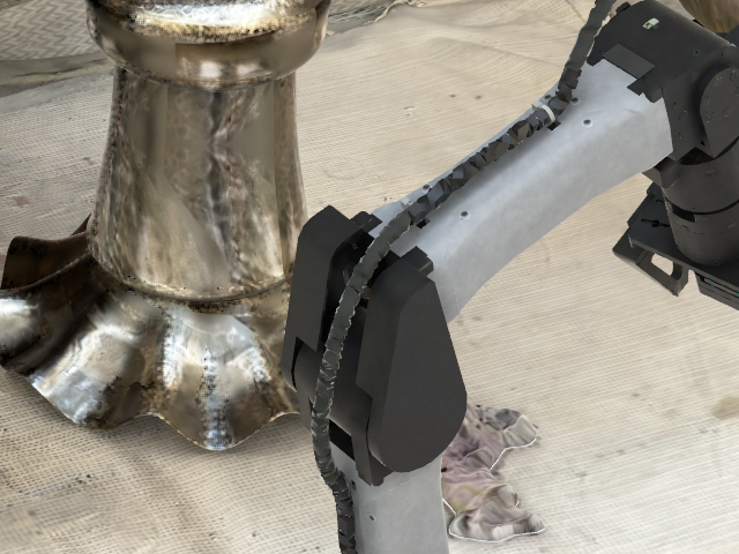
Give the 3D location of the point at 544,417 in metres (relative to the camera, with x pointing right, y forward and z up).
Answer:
(0.142, 2.059, -0.114)

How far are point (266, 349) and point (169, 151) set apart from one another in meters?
0.181

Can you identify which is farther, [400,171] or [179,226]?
[400,171]

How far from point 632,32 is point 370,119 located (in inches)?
39.85

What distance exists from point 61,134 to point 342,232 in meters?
1.048

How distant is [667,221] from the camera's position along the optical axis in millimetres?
1593

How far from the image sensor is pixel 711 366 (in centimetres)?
213.9

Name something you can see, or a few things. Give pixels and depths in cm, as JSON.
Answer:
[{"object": "crumpled rag cloth", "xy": [497, 518], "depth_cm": 193.1}]

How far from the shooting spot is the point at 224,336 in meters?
2.019

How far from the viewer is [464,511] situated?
76.27 inches

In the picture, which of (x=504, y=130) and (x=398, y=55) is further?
(x=398, y=55)

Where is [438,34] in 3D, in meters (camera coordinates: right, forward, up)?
(0.070, 2.592, 0.248)

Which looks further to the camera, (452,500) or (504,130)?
(452,500)

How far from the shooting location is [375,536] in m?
1.467

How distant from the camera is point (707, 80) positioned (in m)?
1.426

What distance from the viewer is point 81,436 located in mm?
1997

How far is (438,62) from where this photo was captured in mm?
2537

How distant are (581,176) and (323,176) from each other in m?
0.955
